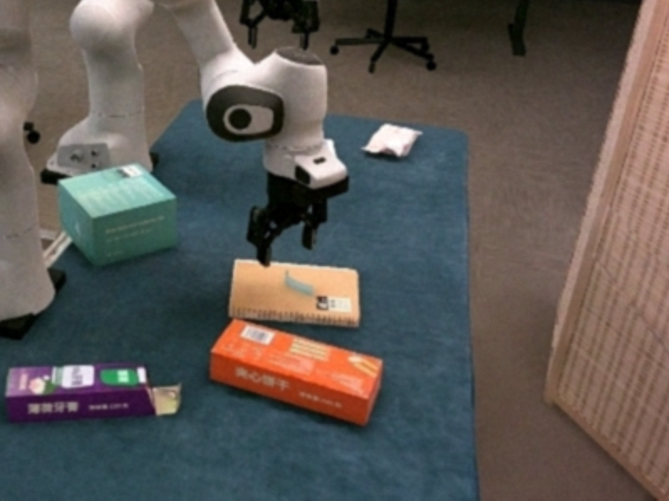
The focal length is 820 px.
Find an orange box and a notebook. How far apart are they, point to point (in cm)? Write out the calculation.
Orange box: pixel (237, 364), depth ≈ 114.5 cm
Notebook: pixel (334, 305), depth ≈ 133.1 cm
Difference in the image plane ≈ 17.1 cm
Depth difference = 133.1 - 114.5 = 18.6 cm
Total distance = √(difference in the image plane² + depth difference²) = √(17.1² + 18.6²) = 25.3 cm
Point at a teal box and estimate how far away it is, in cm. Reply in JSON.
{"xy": [133, 206], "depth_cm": 142.0}
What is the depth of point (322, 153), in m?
1.21
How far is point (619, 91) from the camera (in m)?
2.27
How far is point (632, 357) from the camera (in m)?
1.95
